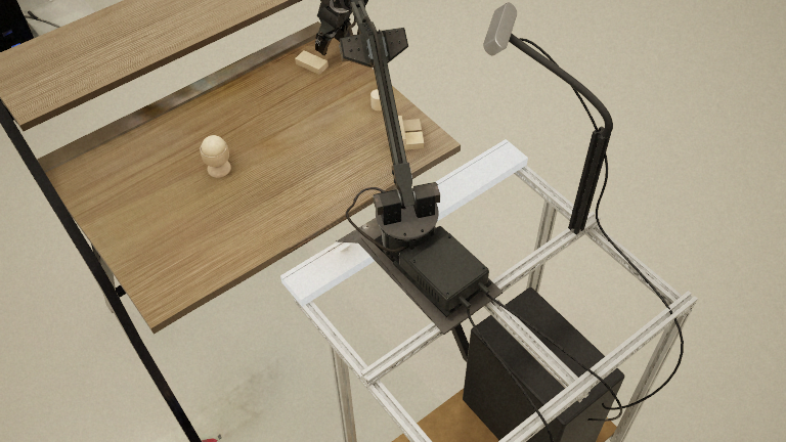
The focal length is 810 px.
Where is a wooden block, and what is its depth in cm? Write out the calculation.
Position in the image: (319, 67)
Edges: (297, 56), (325, 68)
Size in pixels = √((325 − 297)² + (68 − 56)²) = 30 px
True size ≈ 6.3 cm
Depth = focal length × true size / size in pixels = 810 × 6.3 / 30 = 170.1 cm
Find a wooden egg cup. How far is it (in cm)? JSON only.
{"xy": [216, 169], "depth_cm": 145.0}
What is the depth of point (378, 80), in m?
1.251
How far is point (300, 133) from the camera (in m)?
1.519
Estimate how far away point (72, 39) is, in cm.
148.9
